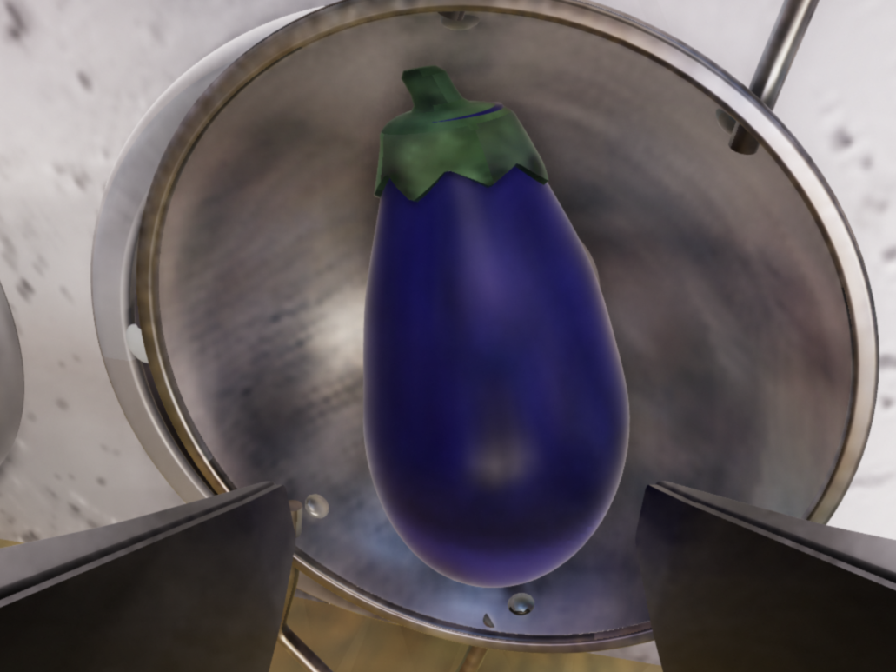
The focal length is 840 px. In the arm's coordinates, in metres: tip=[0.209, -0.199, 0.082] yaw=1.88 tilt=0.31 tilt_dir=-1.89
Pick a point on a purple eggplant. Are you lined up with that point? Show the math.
Purple eggplant: at (467, 252)
Spot straight below the gripper: (521, 370)
Offset right in the image ~ -0.001 m
Offset up in the image ~ 0.033 m
Image right, in the arm's axes = (cos(yaw), sin(yaw)) = (cos(1.88), sin(1.88)) = (-0.304, 0.953)
Image up, in the arm's axes = (-sin(yaw), cos(yaw)) = (-0.953, -0.304)
Move = offset right * image right + offset up * image up = -0.001 * (-0.304, 0.953) + 0.033 * (-0.953, -0.304) = (-0.031, -0.011) m
New position = tip + move = (0.209, -0.199) + (-0.031, -0.011) = (0.178, -0.210) m
Distance to move = sqrt((-0.031)**2 + (-0.011)**2) = 0.033 m
Lined up (within 0.02 m)? 0.033 >= 0.02, so no
